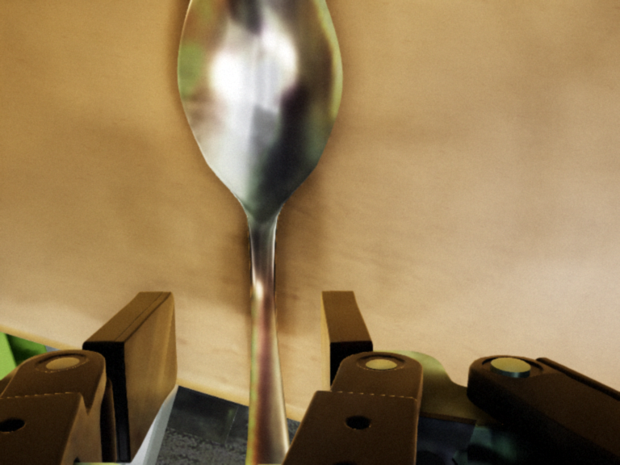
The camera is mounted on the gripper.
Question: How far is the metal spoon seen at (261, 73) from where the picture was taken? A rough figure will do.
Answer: 14cm

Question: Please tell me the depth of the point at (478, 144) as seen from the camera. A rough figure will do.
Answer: 15cm

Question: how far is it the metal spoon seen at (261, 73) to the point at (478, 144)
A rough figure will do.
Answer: 5cm

